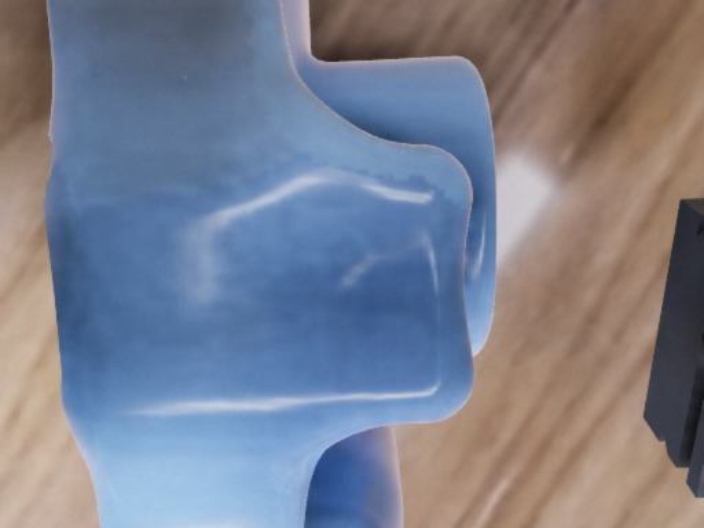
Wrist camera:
The camera is separated from the spot at 294,290 by 6.3cm.
From the camera's viewpoint, the farther of the spot at 333,259 and the spot at 579,157 is the spot at 579,157.
From the lens, the spot at 345,116 is about 8.1cm away.
From where the picture was taken, the spot at 402,125 is about 7.9cm away.
The camera sees the spot at 255,323 at a depth of 6.2cm.
From the viewpoint of this photo, the spot at 424,121 is 7.9cm away.
Straight-line distance, the spot at 345,116 to the spot at 402,125: 0.6cm.
